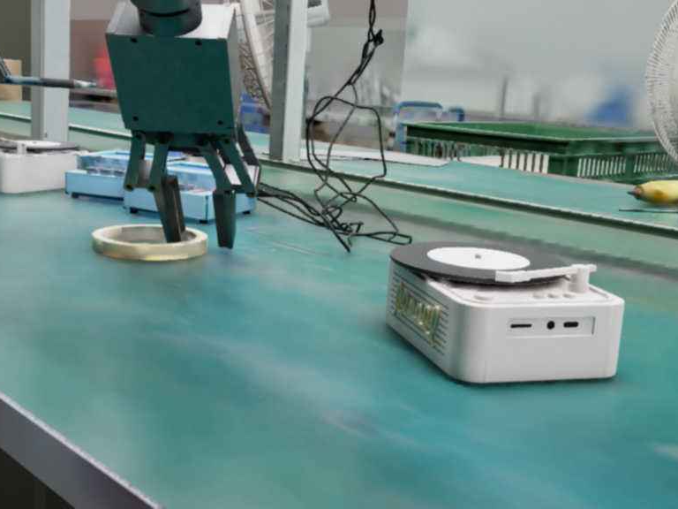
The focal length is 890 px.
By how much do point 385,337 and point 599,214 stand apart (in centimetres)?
67.0

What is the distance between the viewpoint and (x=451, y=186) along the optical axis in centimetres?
135.7

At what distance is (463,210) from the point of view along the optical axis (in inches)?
46.24

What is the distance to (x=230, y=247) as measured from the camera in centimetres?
74.3

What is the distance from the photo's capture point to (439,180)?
1425 millimetres

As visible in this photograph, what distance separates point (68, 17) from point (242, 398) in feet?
3.134

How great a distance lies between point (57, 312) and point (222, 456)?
0.229 meters

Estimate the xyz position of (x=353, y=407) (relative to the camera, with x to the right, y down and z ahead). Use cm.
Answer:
(0.7, 7.2, 42.0)

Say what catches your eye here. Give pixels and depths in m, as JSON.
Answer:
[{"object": "white record player", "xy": [485, 331], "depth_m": 0.453}, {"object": "black cables", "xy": [266, 194], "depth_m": 0.893}, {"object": "yellow tape roll", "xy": [107, 239], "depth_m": 0.711}]

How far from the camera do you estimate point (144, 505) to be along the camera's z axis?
321 mm

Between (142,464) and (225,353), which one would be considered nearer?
(142,464)

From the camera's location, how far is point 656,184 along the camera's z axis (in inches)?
49.64

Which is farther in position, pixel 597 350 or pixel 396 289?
pixel 396 289

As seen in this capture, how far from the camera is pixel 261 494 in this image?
1.080ft

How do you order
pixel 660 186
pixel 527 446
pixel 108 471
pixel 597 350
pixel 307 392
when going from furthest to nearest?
pixel 660 186 → pixel 597 350 → pixel 307 392 → pixel 527 446 → pixel 108 471

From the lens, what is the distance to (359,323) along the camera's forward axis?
22.06 inches

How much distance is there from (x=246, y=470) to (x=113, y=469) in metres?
0.051

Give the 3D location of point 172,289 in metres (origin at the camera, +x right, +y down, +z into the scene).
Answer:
(-0.115, 0.024, 0.617)
